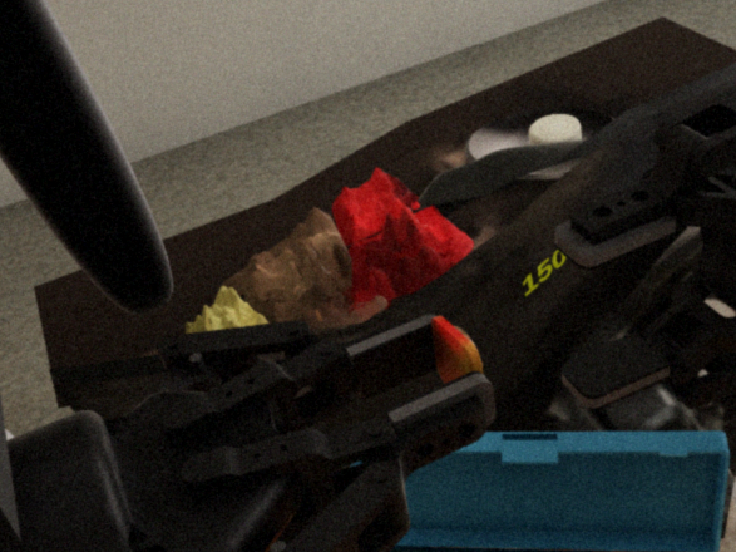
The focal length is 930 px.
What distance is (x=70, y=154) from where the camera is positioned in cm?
68.6

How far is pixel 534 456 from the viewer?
1.447ft

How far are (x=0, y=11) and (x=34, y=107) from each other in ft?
0.233

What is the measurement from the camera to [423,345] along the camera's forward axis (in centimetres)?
34.8

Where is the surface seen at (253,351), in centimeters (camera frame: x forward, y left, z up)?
(35.1, 4.3, -2.9)

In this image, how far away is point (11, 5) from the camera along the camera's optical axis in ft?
2.033

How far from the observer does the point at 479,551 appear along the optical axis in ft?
1.648

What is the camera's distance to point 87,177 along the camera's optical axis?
703 mm

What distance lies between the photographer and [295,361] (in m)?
0.339

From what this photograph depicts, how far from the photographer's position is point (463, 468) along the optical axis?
18.75 inches

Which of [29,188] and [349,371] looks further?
[29,188]

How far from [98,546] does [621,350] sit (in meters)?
0.215

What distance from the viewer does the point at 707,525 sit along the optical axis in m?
0.481

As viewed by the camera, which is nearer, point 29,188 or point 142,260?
point 29,188

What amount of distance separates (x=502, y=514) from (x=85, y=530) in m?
0.278

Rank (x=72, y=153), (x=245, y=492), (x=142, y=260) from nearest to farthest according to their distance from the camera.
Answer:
1. (x=245, y=492)
2. (x=72, y=153)
3. (x=142, y=260)

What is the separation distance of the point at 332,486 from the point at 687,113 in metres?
0.180

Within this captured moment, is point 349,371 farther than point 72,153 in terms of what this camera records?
No

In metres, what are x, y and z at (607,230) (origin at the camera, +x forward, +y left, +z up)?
(0.321, -0.083, 0.016)

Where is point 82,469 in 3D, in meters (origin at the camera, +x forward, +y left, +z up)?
(0.280, 0.086, -0.058)

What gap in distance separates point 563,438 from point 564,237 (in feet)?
0.497

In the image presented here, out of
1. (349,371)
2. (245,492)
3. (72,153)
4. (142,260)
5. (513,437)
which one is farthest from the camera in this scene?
(142,260)

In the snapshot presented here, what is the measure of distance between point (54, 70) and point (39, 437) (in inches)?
17.01
